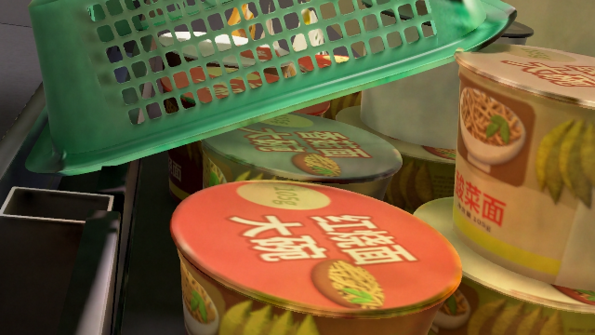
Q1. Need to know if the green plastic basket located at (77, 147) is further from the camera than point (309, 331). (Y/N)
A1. Y

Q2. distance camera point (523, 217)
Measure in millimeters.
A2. Looks like 391 millimeters.

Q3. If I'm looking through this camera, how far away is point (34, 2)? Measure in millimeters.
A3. Roughly 432 millimeters.

